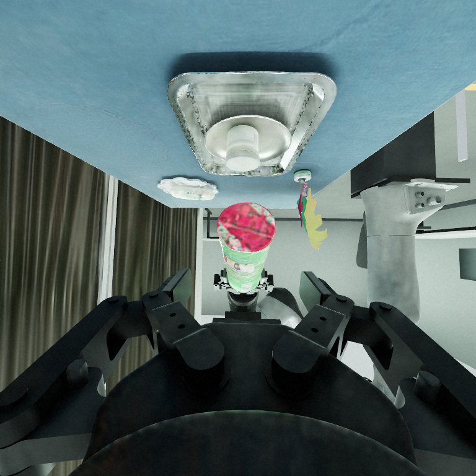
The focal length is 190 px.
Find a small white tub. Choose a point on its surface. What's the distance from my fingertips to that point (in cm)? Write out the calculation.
Where the fingertips would meet: pixel (245, 278), depth ≈ 15.2 cm
Small white tub: pixel (238, 136), depth ≈ 26.8 cm
Ahead = object depth - fingertip depth = 26.8 - 15.2 = 11.6 cm
Right of the fingertips ≈ -0.5 cm
Down from the fingertips ≈ -18.0 cm
Total distance = √(ahead² + right² + down²) = √(11.6² + (-0.5)² + (-18.0)²) = 21.4 cm
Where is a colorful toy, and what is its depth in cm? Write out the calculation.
Position in the image: (308, 209)
Opposite edges: (297, 170), (319, 245)
Span in pixels = √((319 - 297)² + (245 - 170)²) = 78 px
Actual span ≈ 18.2 cm
Distance = focal length · actual span / span in pixels = 190 · 18.2 / 78 = 44.3 cm
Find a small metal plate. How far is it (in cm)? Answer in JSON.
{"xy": [269, 141], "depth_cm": 31.3}
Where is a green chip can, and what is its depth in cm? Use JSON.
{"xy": [255, 237], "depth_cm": 21.4}
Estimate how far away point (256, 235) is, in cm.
21.5
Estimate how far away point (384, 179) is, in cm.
49.4
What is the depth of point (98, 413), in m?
0.049
